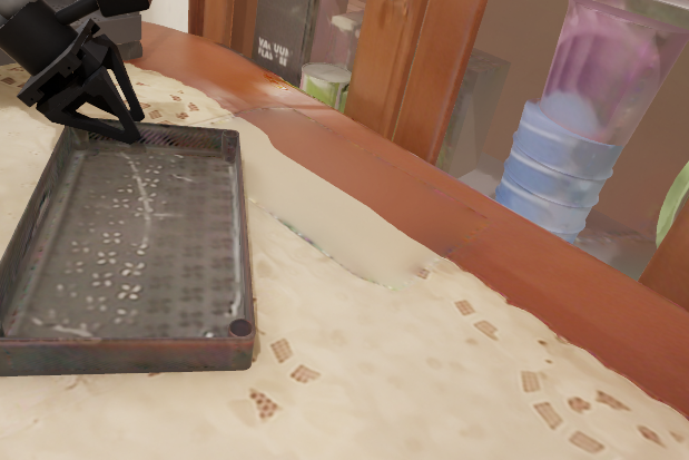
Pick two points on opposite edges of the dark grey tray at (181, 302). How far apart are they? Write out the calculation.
Physical span ≈ 17.6 cm
Edge pixels: (4, 250), (247, 244)
Apparent span = √((247 - 4)² + (250 - 244)²) = 243 px
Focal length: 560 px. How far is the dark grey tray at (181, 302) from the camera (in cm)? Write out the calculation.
Distance from the camera = focal length · physical span / apparent span = 560 · 17.6 / 243 = 40.6 cm
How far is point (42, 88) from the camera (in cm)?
50.8
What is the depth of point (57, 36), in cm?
48.3
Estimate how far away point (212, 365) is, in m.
0.357
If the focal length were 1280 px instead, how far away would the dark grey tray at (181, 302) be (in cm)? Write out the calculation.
Distance from the camera = focal length · physical span / apparent span = 1280 · 17.6 / 243 = 92.7 cm
